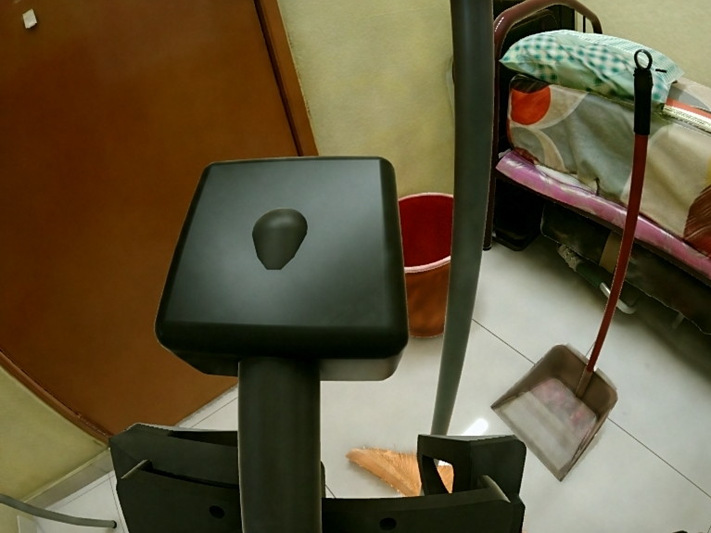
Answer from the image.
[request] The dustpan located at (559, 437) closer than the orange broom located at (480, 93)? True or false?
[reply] false
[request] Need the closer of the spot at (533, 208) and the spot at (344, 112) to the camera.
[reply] spot at (344, 112)
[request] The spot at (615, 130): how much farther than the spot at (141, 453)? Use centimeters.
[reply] 49.9
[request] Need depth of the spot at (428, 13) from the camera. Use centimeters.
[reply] 71.1
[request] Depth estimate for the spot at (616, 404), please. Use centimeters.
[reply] 65.8
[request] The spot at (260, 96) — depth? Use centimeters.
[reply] 60.8
